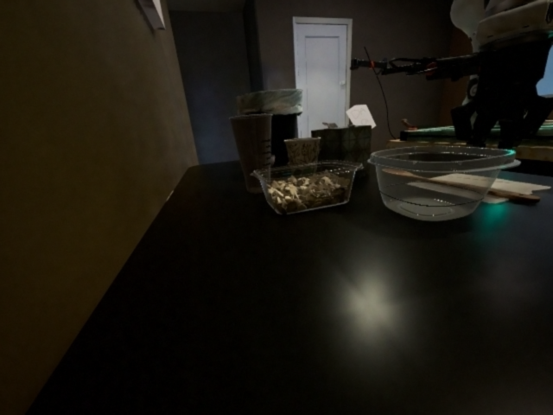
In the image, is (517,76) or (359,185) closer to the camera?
(517,76)

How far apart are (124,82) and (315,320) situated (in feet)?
1.67

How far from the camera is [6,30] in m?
0.17

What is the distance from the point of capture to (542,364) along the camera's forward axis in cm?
12.8

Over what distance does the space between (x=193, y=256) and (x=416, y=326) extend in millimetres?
238

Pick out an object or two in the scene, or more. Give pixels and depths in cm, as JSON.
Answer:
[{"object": "empty clear plastic bowl", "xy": [415, 170], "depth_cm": 27.6}, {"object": "bin liner", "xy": [272, 104], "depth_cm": 81.8}, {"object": "tall cup", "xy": [253, 137], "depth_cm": 46.9}, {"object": "clear container", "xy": [298, 194], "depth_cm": 36.5}, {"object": "wooden spoon", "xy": [529, 197], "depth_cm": 33.7}]

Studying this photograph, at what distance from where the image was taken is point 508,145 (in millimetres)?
369

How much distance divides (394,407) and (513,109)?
47.0cm

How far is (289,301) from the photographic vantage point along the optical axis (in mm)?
191

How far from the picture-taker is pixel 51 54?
21.8 cm

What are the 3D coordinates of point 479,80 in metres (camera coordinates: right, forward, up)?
(0.330, 0.357, 0.206)

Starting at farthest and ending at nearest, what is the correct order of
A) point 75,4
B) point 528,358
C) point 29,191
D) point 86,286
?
point 75,4
point 86,286
point 29,191
point 528,358

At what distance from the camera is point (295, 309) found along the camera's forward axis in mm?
182

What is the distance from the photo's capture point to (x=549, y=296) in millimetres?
173

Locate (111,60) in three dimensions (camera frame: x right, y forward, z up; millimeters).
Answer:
(-273, 362, 242)

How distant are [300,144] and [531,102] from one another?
38.8 cm

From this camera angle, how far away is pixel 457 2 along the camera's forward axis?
607mm

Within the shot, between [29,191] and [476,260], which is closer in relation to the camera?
[29,191]
